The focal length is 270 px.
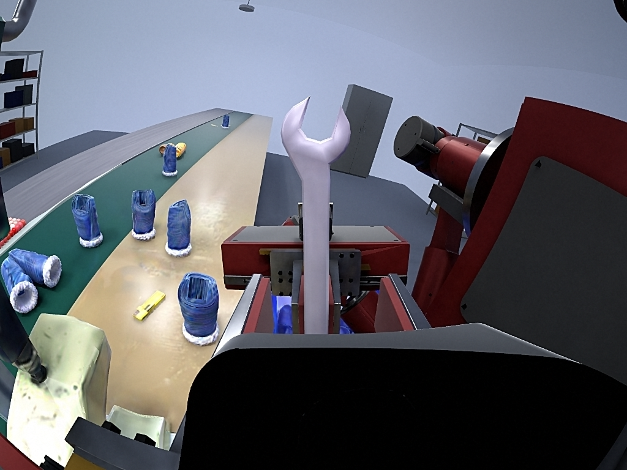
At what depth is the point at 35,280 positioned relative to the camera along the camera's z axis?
373 mm

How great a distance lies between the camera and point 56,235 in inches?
21.62

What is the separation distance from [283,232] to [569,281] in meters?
0.25

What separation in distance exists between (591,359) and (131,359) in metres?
0.59

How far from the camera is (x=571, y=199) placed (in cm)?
13.3

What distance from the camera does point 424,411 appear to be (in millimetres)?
21

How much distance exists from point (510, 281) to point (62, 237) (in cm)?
98.2

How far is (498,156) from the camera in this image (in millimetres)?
233

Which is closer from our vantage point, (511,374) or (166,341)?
(511,374)

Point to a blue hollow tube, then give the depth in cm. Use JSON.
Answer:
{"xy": [204, 298], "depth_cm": 42.8}

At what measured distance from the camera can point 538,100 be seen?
0.531 feet

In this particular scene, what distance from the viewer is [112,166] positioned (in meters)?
1.07

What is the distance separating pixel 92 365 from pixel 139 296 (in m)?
0.44

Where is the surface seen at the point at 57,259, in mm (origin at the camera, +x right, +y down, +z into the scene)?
(-581, 56, 419)

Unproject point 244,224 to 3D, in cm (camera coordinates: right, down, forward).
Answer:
(-23.6, -3.7, 90.7)

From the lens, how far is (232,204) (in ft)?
3.34

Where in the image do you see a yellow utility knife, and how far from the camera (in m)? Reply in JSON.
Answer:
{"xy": [151, 302], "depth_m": 0.485}

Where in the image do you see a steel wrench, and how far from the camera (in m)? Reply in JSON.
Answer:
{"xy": [315, 152], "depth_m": 0.106}

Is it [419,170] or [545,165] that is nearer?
[545,165]

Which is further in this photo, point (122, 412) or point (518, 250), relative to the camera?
point (122, 412)
